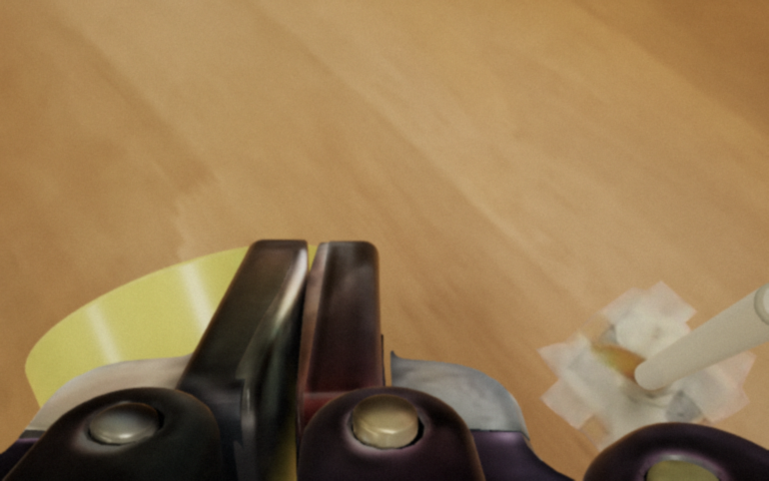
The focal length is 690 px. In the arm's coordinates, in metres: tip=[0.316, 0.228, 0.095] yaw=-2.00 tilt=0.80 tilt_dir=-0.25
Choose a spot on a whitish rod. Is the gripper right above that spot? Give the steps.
Whitish rod: at (675, 365)
Where the gripper would land: (426, 429)
Offset right in the picture ≈ 0.058 m
Offset up in the picture ≈ 0.006 m
Picture right, in the arm's axes = (cos(yaw), sin(yaw)) = (cos(-2.00), sin(-2.00)) = (-0.416, -0.909)
Picture up, in the arm's axes = (-sin(yaw), cos(yaw)) = (0.909, -0.416)
Move = offset right × picture right + offset up × picture up = 0.058 × (-0.416, -0.909) + 0.006 × (0.909, -0.416) = (-0.019, -0.055) m
New position = tip + move = (0.316, 0.228) + (-0.019, -0.055) = (0.297, 0.173) m
Length of the move = √((-0.019)² + (-0.055)²) = 0.058 m
Lined up (within 0.02 m)? 0.058 ≥ 0.02, so no
